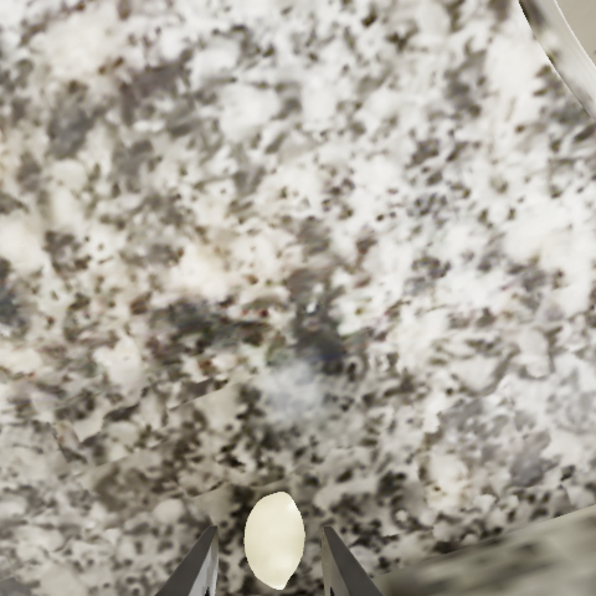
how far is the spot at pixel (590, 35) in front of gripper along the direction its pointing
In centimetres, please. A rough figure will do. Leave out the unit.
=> 13
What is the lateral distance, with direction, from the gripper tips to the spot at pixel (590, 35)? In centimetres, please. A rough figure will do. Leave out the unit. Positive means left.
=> -20
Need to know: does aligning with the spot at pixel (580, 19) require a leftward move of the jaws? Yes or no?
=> No
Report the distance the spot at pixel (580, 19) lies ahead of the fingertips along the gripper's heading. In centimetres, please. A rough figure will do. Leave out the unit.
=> 13
